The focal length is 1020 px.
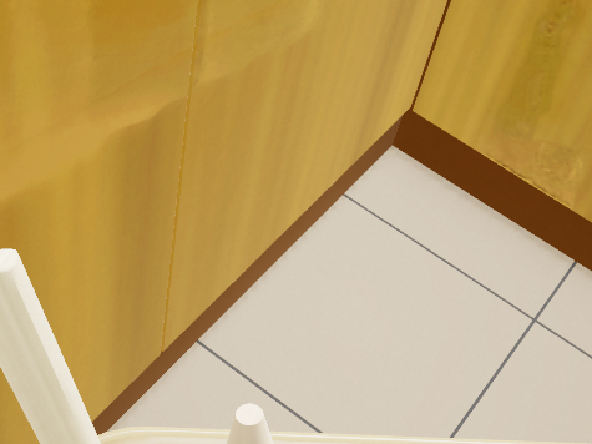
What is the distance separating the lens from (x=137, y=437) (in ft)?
0.510

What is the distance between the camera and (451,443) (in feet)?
0.531

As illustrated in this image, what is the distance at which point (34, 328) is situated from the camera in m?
0.126

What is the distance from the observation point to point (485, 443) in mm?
163

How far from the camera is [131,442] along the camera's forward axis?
0.508 feet

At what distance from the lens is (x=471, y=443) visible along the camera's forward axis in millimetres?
162

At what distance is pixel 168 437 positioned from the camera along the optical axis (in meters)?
0.156

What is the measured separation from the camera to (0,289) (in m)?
0.121

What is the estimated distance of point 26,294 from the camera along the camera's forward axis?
12.3 cm
